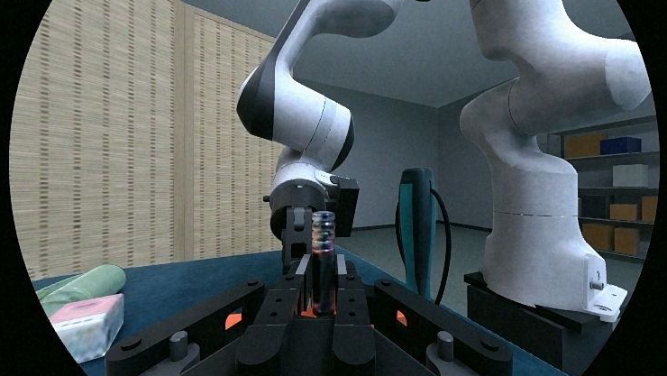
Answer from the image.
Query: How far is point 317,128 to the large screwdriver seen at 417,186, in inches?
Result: 7.7 inches
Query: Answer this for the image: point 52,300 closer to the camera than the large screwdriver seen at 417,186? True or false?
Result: false
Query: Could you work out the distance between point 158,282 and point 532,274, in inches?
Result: 26.7 inches
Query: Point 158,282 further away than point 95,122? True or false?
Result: false
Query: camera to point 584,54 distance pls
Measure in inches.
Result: 11.2 inches
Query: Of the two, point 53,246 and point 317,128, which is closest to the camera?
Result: point 317,128
